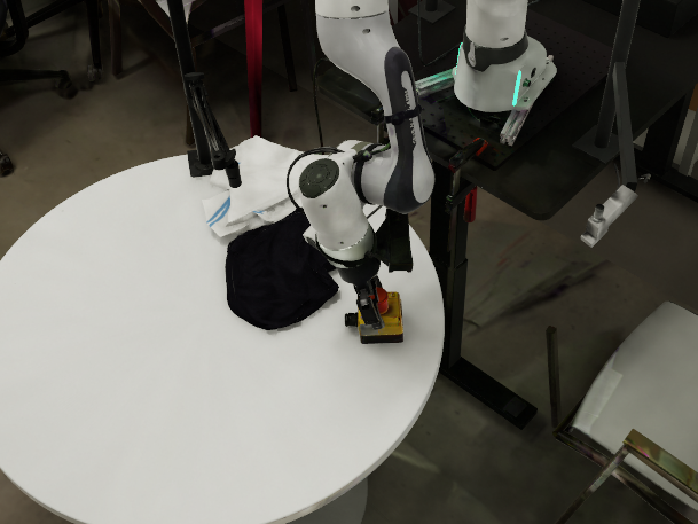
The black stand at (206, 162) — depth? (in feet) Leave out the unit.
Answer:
6.6
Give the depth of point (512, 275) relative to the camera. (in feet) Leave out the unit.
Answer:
8.9
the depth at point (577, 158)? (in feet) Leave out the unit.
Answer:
5.9
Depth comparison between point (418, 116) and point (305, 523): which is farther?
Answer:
point (305, 523)
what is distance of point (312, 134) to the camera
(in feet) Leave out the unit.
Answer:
10.3
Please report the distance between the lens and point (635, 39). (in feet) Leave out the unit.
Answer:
6.7
